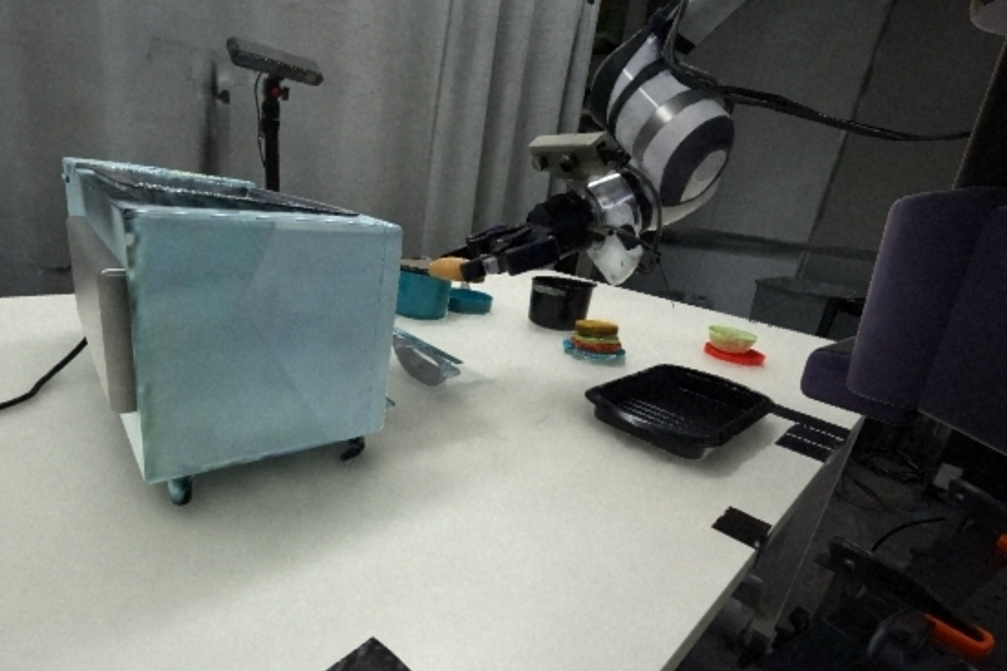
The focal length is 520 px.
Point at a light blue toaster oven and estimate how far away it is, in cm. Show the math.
Position in the image: (253, 362)
Edge pixels: (87, 340), (400, 261)
Apparent span = √((400 − 87)² + (340 − 261)²) = 323 px
True span ≈ 21.5 cm
Distance from the camera = focal length × true span ÷ apparent span = 520 × 21.5 ÷ 323 = 34.6 cm
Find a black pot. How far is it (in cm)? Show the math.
Position in the image: (547, 308)
Edge pixels: (530, 299), (588, 308)
Apparent span = √((588 − 530)² + (308 − 299)²) = 59 px
True span ≈ 10.5 cm
Distance from the camera = focal length × true span ÷ apparent span = 520 × 10.5 ÷ 59 = 92.5 cm
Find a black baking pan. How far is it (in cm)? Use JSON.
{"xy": [689, 412], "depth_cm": 64.8}
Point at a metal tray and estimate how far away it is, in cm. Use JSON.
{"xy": [167, 194], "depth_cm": 31.7}
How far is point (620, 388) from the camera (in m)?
0.640
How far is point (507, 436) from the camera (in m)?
0.534
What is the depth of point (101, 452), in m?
0.420
